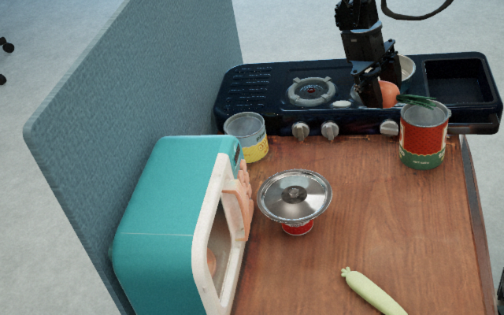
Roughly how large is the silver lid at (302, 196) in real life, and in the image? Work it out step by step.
Real size ≈ 9.9 cm
Edges: (256, 196), (332, 196)
Size in pixels = 332 − 256 = 76 px
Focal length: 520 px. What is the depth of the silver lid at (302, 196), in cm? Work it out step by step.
Depth = focal length × real size / size in pixels = 520 × 9.9 / 76 = 67.7 cm
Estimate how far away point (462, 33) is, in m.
2.361
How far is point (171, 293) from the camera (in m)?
0.557
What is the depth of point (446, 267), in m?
0.638
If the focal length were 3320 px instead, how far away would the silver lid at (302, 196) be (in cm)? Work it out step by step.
Depth = focal length × real size / size in pixels = 3320 × 9.9 / 76 = 432.5 cm
